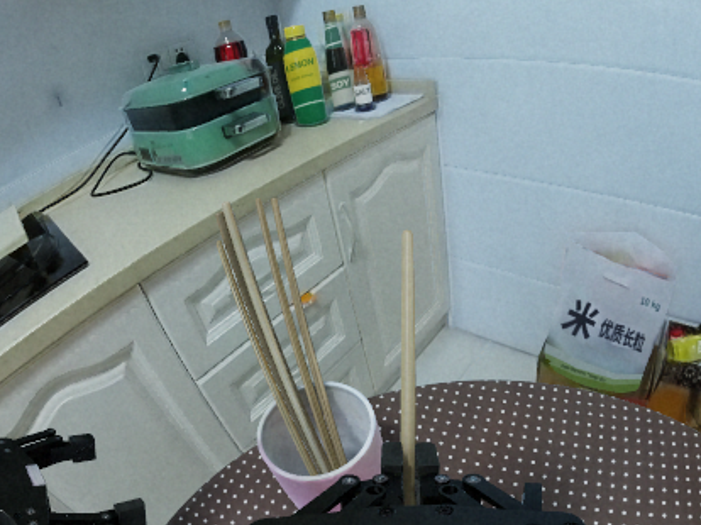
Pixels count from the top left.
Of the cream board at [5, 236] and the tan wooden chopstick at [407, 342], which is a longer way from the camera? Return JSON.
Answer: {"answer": "cream board"}
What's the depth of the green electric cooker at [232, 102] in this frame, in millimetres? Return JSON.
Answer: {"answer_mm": 796}
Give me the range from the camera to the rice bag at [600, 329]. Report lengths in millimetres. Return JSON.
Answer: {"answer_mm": 856}
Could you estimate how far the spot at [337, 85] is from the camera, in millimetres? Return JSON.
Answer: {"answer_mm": 1032}
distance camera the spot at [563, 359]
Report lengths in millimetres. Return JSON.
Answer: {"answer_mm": 981}
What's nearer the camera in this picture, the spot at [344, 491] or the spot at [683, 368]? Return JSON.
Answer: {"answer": "spot at [344, 491]"}
